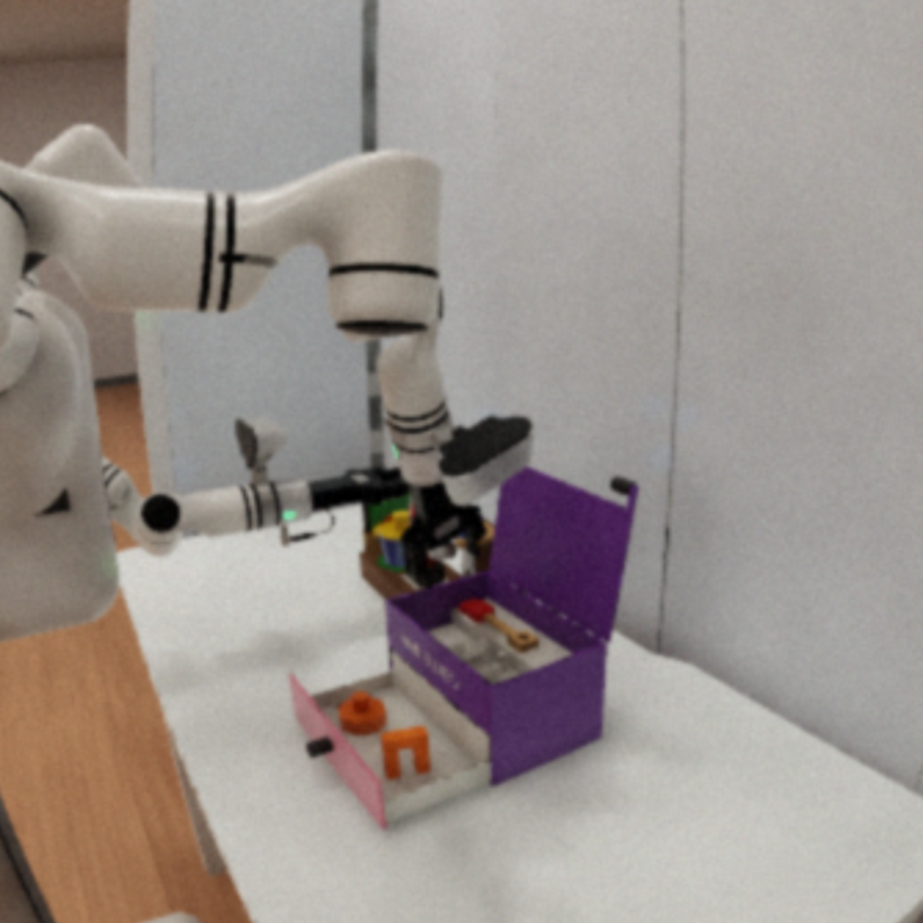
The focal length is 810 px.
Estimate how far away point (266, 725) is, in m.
0.84
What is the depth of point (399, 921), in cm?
57.8
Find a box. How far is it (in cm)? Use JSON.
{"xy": [537, 708], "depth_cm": 76.1}
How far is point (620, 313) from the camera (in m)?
1.01
